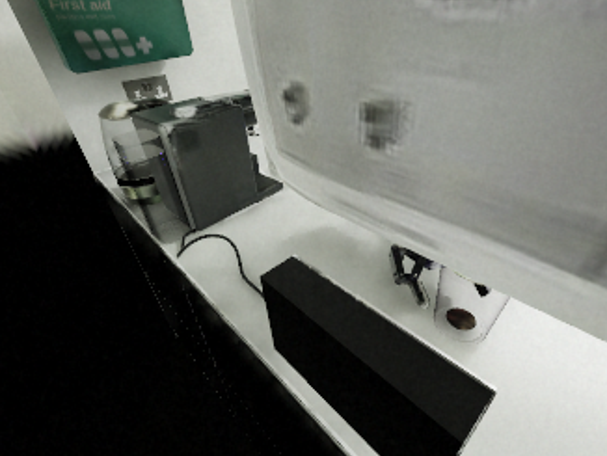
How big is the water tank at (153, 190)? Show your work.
True span: about 23.8 cm
Opposite edges: (133, 130), (172, 243)
Apparent span = sqrt((172 - 133)^2 + (243 - 130)^2) = 120 px
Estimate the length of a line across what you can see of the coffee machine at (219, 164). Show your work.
True span: about 26.5 cm
Opposite edges: (187, 100), (242, 210)
Apparent span = sqrt((242 - 187)^2 + (210 - 100)^2) = 123 px
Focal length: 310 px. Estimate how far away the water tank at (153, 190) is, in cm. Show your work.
Depth = focal length * true span / apparent span = 310 * 23.8 / 120 = 61.5 cm
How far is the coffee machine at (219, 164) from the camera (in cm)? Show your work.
Depth = focal length * true span / apparent span = 310 * 26.5 / 123 = 66.8 cm
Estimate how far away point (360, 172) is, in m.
0.148
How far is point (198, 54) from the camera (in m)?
1.111
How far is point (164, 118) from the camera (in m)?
0.621
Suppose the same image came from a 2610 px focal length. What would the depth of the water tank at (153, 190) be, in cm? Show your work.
Depth = focal length * true span / apparent span = 2610 * 23.8 / 120 = 517.6 cm
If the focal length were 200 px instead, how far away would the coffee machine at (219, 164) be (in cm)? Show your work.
Depth = focal length * true span / apparent span = 200 * 26.5 / 123 = 43.1 cm
